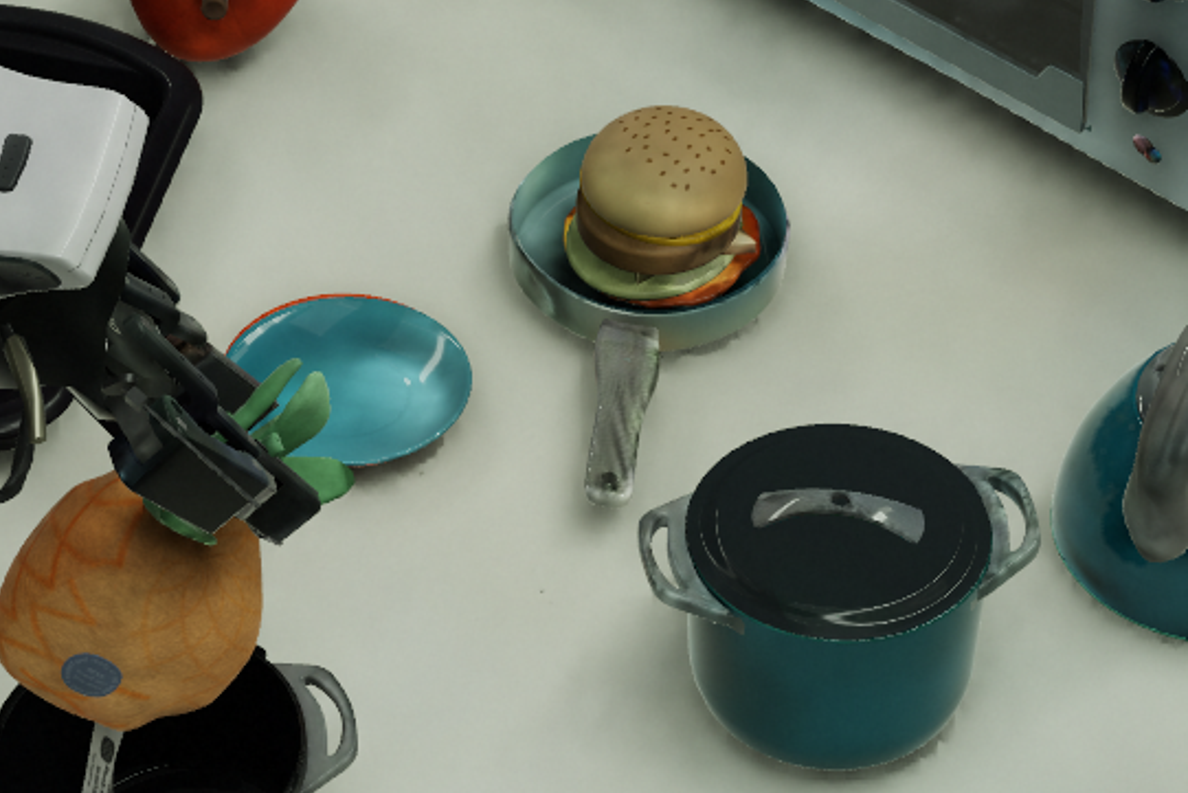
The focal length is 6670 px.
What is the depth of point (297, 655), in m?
2.54
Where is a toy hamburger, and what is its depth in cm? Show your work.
Pixel: (679, 209)
Opposite edges: (662, 105), (662, 306)
Span in pixels = 306 - 105 = 201 px
Actual span ≈ 8.1 cm
Depth = focal length × actual span / span in pixels = 6670 × 8.1 / 201 = 268.8 cm
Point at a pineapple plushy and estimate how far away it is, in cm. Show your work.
Pixel: (154, 633)
Opposite edges: (22, 547), (205, 704)
Span in pixels = √((205 - 22)² + (704 - 547)²) = 241 px
Actual span ≈ 8.6 cm
Depth = focal length × actual span / span in pixels = 6670 × 8.6 / 241 = 238.0 cm
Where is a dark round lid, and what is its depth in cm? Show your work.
Pixel: (828, 490)
Opposite edges: (685, 532), (989, 532)
Span in pixels = 989 - 685 = 304 px
Actual span ≈ 11.3 cm
Depth = focal length × actual span / span in pixels = 6670 × 11.3 / 304 = 247.9 cm
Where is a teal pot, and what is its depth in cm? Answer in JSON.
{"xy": [888, 686], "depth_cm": 245.2}
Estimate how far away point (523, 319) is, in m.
2.67
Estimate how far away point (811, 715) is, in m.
2.46
